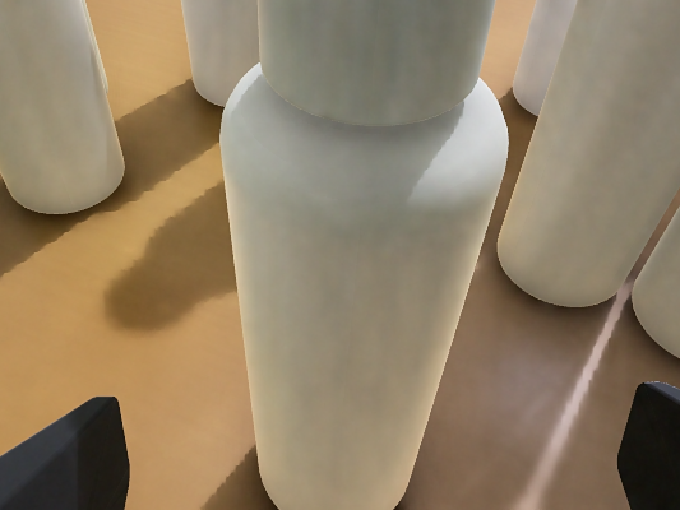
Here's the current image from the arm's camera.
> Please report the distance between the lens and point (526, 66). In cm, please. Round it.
The camera is 24 centimetres from point (526, 66).
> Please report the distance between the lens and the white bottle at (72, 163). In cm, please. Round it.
The camera is 19 centimetres from the white bottle at (72, 163).
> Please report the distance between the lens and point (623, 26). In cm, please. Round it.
The camera is 13 centimetres from point (623, 26).
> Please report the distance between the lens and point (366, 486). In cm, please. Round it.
The camera is 12 centimetres from point (366, 486).
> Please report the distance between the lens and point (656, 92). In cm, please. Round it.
The camera is 13 centimetres from point (656, 92).
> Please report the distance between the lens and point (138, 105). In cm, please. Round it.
The camera is 25 centimetres from point (138, 105).
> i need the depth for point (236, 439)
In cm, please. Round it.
Depth: 16 centimetres.
